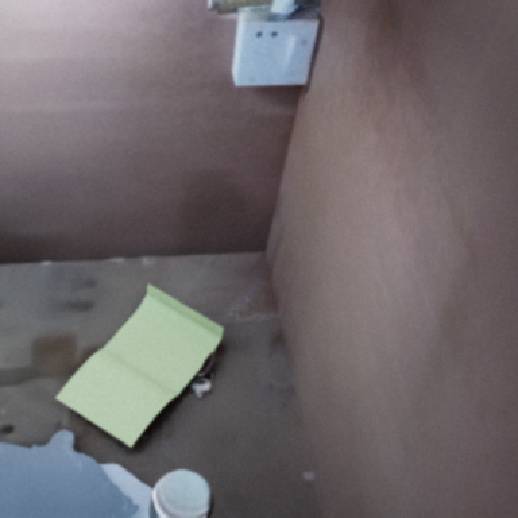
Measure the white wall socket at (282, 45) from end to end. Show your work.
Actual size ≈ 9.0 cm
Endpoints: (234, 45), (314, 45)
Size in the image = 314 - 234 = 80 px
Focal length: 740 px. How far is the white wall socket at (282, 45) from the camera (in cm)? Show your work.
Distance from the camera = focal length · actual size / size in the image = 740 · 9.0 / 80 = 83.2 cm
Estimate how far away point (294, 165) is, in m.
0.968
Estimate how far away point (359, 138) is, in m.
0.723
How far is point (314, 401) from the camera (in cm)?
91.4
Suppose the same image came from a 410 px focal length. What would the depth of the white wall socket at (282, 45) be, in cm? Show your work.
Distance from the camera = focal length · actual size / size in the image = 410 · 9.0 / 80 = 46.1 cm
